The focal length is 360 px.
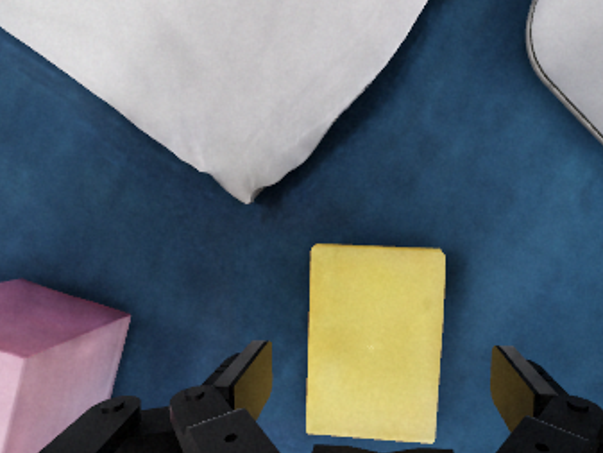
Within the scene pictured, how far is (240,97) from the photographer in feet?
0.618

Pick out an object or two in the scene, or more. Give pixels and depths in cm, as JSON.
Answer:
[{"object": "yellow sponge", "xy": [394, 378], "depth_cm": 17.3}]

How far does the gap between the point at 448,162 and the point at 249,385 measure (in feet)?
0.481

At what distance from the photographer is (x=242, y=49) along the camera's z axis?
18.9 centimetres

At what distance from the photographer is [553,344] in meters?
0.180

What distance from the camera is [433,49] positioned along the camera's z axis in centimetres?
18.3

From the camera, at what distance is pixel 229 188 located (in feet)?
0.631

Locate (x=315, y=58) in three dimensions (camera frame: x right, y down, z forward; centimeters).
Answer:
(1.1, -8.4, 18.1)

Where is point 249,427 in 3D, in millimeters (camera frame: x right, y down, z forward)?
(-9, 42, 78)

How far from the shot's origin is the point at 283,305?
21.3 centimetres

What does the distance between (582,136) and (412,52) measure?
0.102 m

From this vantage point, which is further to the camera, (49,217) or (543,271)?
(49,217)

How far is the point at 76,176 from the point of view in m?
0.234

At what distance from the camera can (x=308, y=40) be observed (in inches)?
7.18

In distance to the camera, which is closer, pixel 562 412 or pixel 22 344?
pixel 562 412

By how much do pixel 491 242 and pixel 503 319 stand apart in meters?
0.045

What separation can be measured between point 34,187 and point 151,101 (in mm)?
91

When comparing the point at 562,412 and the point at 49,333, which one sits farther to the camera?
the point at 49,333
